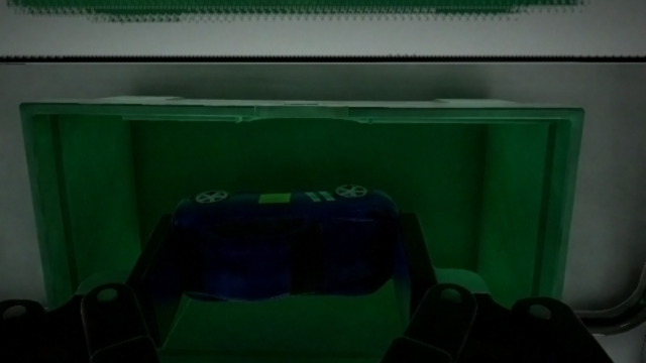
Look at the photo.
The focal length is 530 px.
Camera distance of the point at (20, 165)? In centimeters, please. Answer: 19.6 cm.
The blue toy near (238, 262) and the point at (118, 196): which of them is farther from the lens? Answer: The point at (118, 196).
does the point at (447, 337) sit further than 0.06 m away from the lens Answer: Yes.
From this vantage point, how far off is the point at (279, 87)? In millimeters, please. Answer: 188 mm.
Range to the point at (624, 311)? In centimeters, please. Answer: 19.9 cm.
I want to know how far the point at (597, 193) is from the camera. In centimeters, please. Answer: 19.6 cm.
